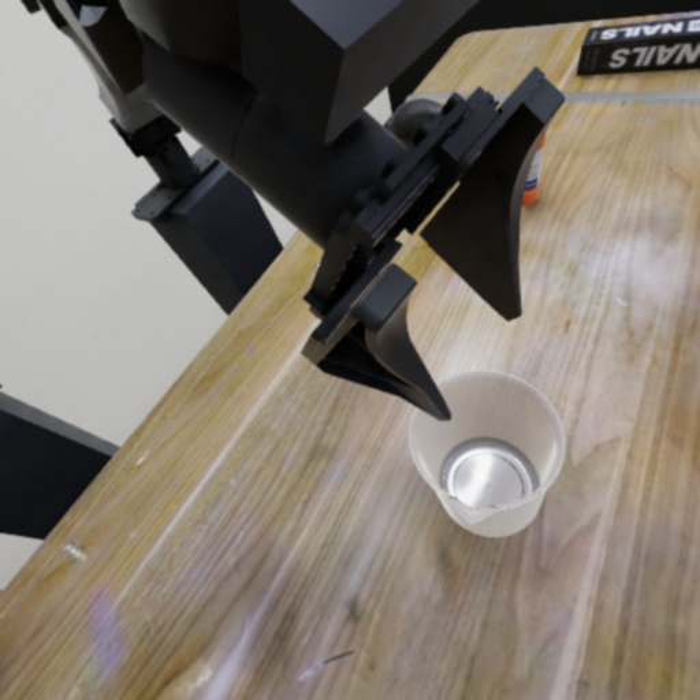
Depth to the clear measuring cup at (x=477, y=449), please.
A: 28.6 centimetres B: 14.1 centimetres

A

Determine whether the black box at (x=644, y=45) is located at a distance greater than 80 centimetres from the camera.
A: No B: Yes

A

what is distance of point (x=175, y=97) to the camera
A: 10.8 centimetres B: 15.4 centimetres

B

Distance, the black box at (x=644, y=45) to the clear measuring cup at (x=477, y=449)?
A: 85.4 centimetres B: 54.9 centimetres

B

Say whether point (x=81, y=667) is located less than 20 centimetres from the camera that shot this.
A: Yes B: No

B

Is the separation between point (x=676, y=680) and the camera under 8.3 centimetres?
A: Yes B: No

B

